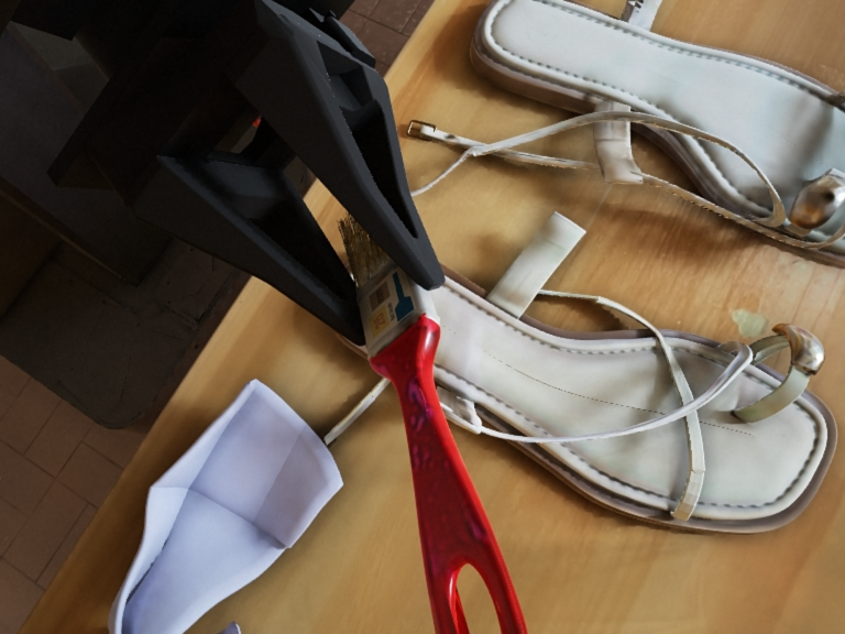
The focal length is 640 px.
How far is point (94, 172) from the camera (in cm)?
20.0
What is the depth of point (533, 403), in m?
0.317
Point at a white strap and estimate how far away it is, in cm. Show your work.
Location: (684, 512)
Endpoints: (683, 520), (697, 419)
Apparent span = √((697 − 683)² + (520 − 419)²) = 102 px
True span ≈ 4.7 cm
Depth = focal length × true span / apparent span = 640 × 4.7 / 102 = 29.5 cm
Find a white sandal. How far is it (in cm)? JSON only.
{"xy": [756, 109], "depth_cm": 35.0}
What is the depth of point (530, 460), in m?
0.324
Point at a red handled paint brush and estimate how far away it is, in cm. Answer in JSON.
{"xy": [442, 523], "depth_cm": 13.0}
